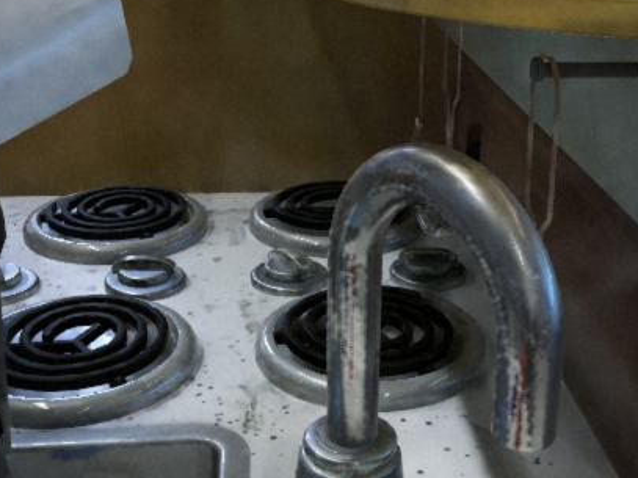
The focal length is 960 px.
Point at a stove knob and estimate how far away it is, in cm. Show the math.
Position in the image: (146, 268)
Edges: (111, 271), (175, 271)
Apparent span = 175 - 111 = 64 px
Real span ≈ 4.2 cm
Depth = focal length * real span / apparent span = 960 * 4.2 / 64 = 63.0 cm
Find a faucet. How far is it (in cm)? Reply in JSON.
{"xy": [351, 271], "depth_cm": 31.7}
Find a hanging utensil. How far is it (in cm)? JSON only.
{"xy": [449, 124], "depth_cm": 56.2}
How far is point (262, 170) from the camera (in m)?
0.806
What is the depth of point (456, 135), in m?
0.810
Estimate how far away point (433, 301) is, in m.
0.601
